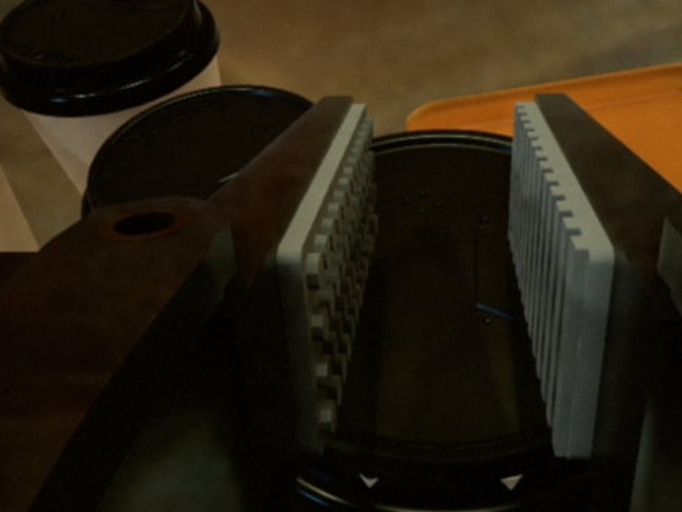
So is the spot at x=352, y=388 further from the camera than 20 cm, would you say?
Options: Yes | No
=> No
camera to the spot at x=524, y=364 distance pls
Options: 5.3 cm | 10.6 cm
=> 10.6 cm
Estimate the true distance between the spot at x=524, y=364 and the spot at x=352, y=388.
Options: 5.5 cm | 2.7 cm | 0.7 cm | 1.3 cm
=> 2.7 cm
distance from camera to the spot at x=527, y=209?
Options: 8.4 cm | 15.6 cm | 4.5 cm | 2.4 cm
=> 8.4 cm
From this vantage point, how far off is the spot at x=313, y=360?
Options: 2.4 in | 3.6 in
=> 2.4 in
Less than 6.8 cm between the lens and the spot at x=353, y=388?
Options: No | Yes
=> No
